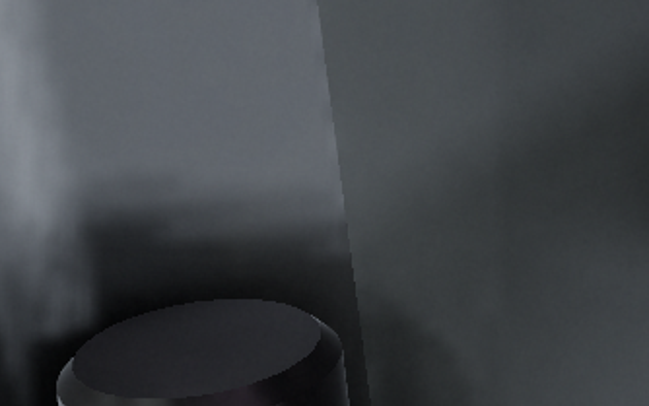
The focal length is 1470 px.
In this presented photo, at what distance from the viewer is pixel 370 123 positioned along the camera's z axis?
3.80 inches

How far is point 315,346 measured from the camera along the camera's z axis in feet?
0.291

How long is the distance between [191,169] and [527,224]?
1.07 inches

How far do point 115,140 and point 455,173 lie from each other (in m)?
0.023

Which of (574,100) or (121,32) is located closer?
(574,100)

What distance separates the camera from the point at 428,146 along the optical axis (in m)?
0.089

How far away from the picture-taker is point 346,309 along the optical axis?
106mm

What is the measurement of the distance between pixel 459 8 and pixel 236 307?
0.027 m

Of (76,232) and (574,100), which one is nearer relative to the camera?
(574,100)

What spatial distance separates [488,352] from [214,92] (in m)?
0.026

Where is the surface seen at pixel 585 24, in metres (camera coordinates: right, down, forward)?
(0.012, -0.009, 0.071)

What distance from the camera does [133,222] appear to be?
3.84 inches

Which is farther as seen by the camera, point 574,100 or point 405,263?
point 405,263

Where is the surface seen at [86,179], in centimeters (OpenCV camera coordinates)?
(-1.6, -0.2, 9.6)

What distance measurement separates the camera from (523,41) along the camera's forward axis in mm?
76

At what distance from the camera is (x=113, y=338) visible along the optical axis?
0.308 ft

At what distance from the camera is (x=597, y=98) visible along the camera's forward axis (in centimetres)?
7.1

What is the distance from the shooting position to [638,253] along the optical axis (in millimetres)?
71

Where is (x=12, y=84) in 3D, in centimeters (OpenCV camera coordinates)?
(-2.0, -0.7, 9.2)

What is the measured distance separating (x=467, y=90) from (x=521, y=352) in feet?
0.051
